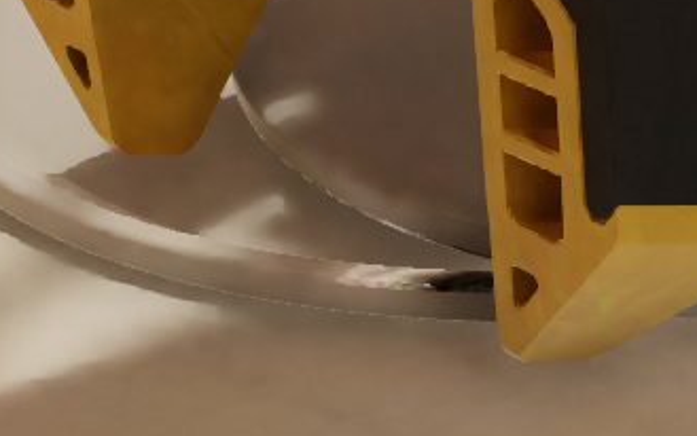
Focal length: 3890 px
From the lens, the spot at (151, 172) is about 0.575m away.
By my estimate, the spot at (399, 92) is 0.556m from the camera.
The z-distance from the camera to the spot at (289, 153) is 0.551m.
The distance between the lens and the spot at (337, 73) is 0.565m.
